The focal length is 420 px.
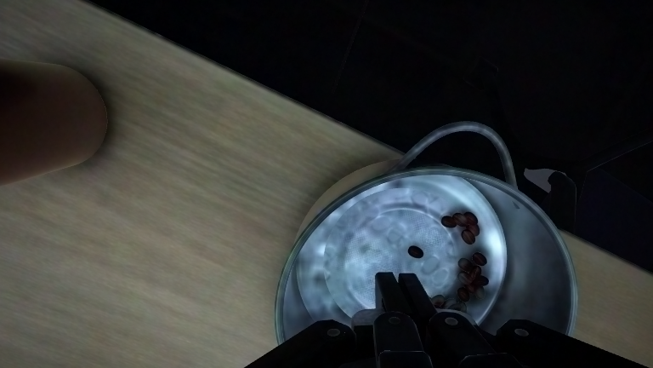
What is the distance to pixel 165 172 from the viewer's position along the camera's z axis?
0.21 m

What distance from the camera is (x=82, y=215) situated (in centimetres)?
21.3

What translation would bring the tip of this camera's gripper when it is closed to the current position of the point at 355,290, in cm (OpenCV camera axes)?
(-1.2, 1.2, 5.3)

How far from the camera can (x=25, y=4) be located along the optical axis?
0.19m

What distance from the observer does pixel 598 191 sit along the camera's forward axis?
1.705ft

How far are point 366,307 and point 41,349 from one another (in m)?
0.18

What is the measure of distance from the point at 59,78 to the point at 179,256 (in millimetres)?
99

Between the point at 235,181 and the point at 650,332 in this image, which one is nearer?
the point at 235,181

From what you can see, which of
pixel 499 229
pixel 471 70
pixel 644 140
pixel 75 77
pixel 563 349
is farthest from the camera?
pixel 471 70

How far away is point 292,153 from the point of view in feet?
0.69

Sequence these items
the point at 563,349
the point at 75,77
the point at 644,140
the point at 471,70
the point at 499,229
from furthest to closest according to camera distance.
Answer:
the point at 471,70, the point at 644,140, the point at 499,229, the point at 75,77, the point at 563,349

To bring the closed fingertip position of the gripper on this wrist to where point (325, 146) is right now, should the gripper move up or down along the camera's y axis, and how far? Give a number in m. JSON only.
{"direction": "up", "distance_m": 0.063}

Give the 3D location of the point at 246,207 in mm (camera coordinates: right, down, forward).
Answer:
(-41, 12, 214)

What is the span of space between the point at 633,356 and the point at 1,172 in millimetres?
313

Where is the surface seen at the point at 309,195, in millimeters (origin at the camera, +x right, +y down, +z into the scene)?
(-9, 6, 214)

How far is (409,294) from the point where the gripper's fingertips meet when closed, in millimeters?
22

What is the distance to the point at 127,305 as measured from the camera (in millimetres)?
223

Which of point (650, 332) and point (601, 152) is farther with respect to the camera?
point (601, 152)

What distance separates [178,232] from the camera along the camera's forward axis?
21.6cm

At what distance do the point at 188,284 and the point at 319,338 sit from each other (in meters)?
0.13

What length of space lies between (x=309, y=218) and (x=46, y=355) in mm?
169

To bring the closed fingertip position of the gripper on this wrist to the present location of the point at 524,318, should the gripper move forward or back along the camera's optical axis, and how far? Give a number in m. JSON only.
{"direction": "forward", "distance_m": 0.029}

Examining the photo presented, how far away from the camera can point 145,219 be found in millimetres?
214

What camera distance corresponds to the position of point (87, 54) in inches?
7.78

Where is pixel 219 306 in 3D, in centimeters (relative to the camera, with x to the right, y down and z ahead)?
(-5.7, 6.5, 22.5)

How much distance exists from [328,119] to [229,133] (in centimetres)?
4.9

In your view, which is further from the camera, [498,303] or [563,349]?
[498,303]
